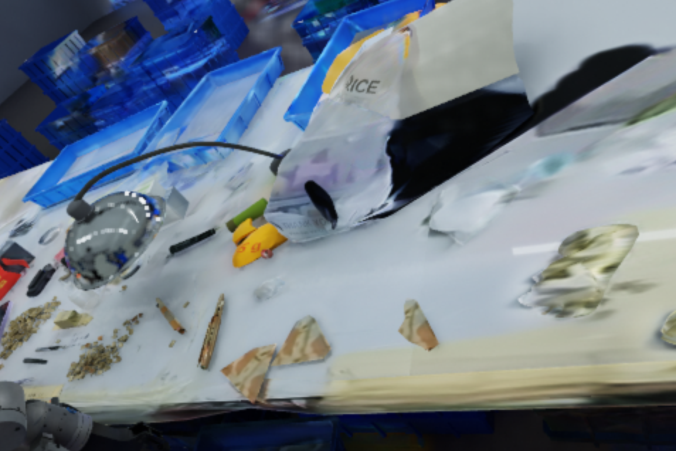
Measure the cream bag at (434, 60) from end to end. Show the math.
True span ≈ 37.4 cm
Endpoints: (350, 103), (512, 22)
Apparent span = √((512 - 350)² + (103 - 22)²) = 181 px
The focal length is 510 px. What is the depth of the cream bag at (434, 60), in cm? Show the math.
Distance = focal length · true span / apparent span = 510 · 37.4 / 181 = 105.4 cm
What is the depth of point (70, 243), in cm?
104.0
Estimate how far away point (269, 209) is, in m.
1.069
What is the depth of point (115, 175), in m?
1.813
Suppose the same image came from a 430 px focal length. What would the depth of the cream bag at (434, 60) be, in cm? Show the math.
Distance = focal length · true span / apparent span = 430 · 37.4 / 181 = 88.9 cm
